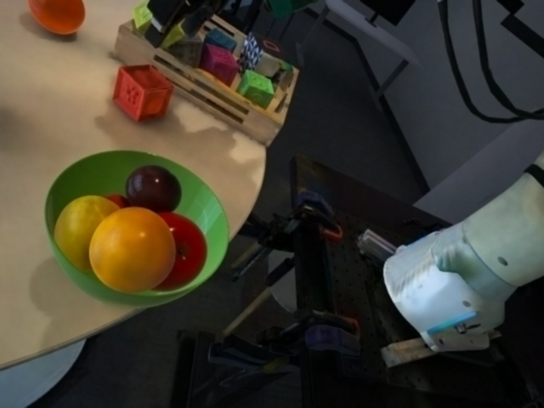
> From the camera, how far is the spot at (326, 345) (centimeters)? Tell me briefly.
Somewhere near 40.3 cm.
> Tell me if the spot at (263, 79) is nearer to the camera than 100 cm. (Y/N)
Y.
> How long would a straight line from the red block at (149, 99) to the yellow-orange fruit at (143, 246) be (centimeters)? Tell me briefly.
It's about 31.2 cm.
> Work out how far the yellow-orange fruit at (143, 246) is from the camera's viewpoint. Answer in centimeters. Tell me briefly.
Somewhere near 22.4 cm.
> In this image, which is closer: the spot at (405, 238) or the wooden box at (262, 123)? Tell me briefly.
Pretty sure it's the wooden box at (262, 123).
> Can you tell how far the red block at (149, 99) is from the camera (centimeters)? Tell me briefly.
Around 46.8 cm.
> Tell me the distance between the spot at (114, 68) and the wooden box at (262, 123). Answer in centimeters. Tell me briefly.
They're about 25.2 cm apart.
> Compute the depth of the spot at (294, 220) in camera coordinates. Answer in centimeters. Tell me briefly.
57.4 cm or so.
